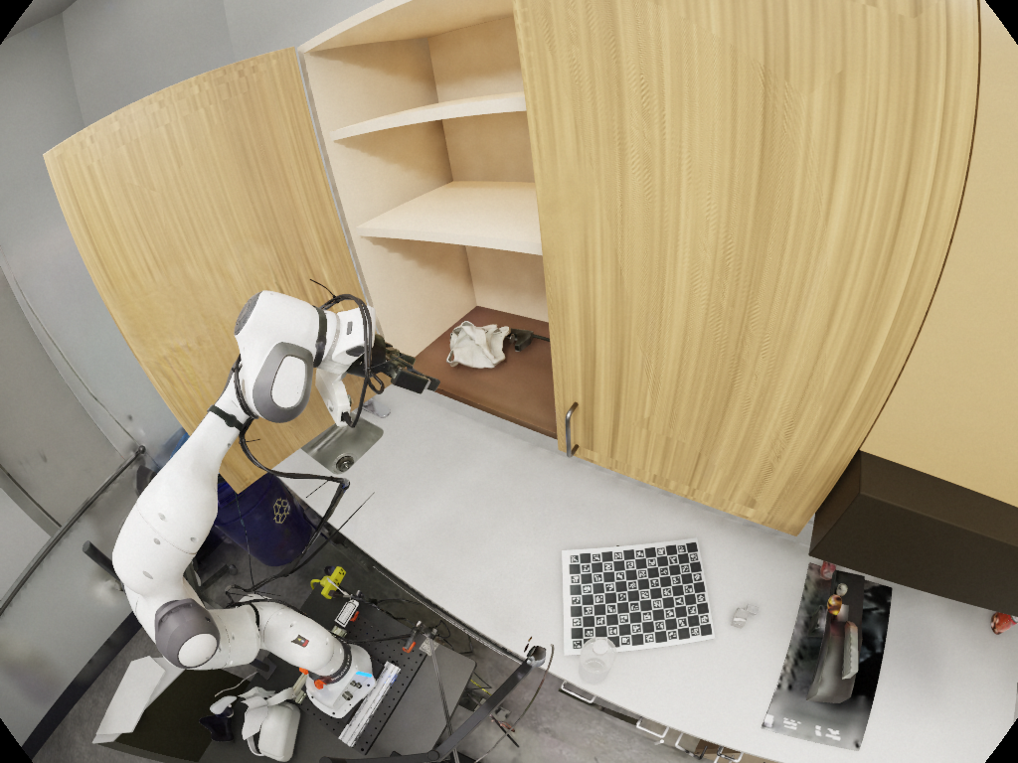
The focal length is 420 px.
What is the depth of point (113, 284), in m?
0.444
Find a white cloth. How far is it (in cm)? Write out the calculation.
Pixel: (482, 352)
Endpoints: (450, 342), (502, 349)
Size in the image = √((502 − 450)² + (349 − 342)²) = 52 px
True size ≈ 11.8 cm
Depth = focal length × true size / size in the image = 420 × 11.8 / 52 = 95.3 cm
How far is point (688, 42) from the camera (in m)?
0.264
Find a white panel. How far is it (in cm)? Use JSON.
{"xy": [143, 669], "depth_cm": 87.6}
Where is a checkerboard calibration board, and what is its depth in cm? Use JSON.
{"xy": [644, 593], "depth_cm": 95.6}
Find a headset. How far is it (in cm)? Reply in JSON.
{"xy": [277, 739], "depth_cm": 69.2}
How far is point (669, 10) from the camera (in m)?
0.252
